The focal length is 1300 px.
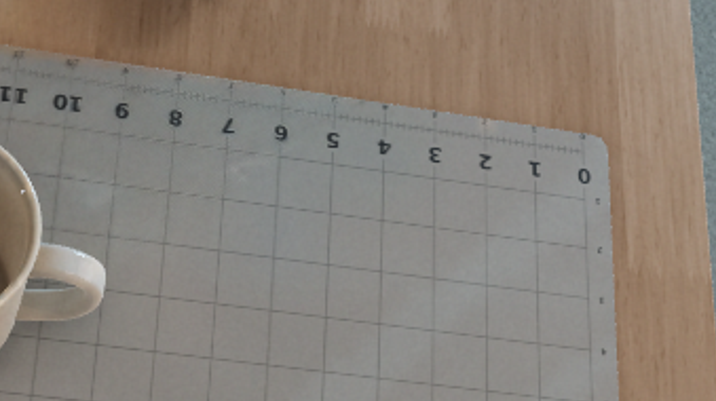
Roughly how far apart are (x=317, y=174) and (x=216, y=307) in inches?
3.30

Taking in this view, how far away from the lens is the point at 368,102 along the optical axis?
2.089 ft

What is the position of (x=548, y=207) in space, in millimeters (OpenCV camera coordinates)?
(91, 4, 643)

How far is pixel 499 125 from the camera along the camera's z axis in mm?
652

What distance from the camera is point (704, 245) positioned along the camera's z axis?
26.06 inches

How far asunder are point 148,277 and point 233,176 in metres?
0.065

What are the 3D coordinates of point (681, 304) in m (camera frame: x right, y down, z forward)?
(0.154, 0.050, 0.646)

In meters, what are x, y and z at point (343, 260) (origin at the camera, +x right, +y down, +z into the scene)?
(-0.007, 0.028, 0.602)

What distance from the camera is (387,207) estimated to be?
61.9 cm

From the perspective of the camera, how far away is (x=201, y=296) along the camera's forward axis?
57.6 cm

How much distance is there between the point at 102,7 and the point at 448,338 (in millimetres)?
228

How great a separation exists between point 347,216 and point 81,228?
12.5 centimetres

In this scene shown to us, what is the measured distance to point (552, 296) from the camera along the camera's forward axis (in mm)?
625

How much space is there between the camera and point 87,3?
2.025 feet

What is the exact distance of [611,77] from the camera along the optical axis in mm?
684

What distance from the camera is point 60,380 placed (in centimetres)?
54.4

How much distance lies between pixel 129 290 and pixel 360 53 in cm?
17.2
